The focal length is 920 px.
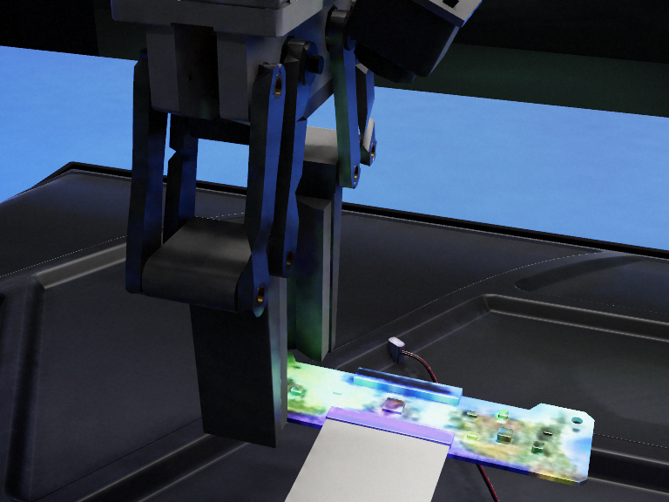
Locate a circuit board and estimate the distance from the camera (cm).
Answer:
(395,436), 26.7 cm

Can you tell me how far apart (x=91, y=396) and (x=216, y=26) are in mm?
213

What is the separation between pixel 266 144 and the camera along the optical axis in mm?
206

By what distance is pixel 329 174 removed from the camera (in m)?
0.281

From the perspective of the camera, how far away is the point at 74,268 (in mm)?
450

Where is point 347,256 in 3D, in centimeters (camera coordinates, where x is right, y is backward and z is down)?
(0.7, -47.6, 0.3)

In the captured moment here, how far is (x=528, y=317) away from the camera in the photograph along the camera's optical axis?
419mm

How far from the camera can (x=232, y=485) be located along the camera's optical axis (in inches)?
12.74

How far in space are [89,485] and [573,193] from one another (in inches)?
16.66

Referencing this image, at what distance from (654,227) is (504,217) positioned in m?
0.097

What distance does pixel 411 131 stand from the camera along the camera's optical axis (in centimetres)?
73.5

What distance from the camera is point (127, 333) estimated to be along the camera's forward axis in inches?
16.02

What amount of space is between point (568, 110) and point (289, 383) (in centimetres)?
56.3

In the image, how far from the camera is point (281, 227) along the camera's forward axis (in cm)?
22.8

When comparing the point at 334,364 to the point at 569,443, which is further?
the point at 334,364

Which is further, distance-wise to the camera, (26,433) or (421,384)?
(26,433)

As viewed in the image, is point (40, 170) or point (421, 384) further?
point (40, 170)

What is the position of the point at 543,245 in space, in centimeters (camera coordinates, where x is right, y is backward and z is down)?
(12.0, -52.7, -0.3)
